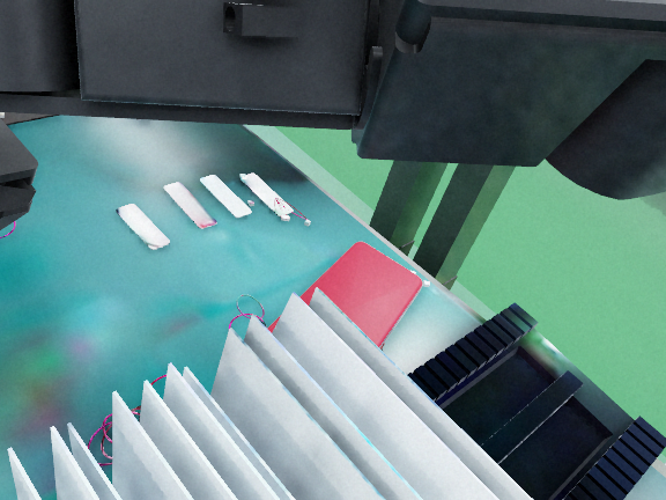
The distance from the camera to the white rectangular bar located at (228, 195) is 58cm.
In the real scene, the white rectangular bar located at (228, 195) and point (161, 448) are separated by 35cm, point to point.
In terms of distance to the camera, between point (660, 397) and point (161, 448) the larger belongs to point (660, 397).
Seen from the camera, point (310, 329) lies at a depth of 30cm.
The extra depth of point (320, 479) over point (249, 87) is 5cm.
Weighing point (123, 374) against point (118, 256) for camera distance, the nearer is point (123, 374).
Taking depth into account, point (249, 87) and point (320, 479) are 17cm apart.
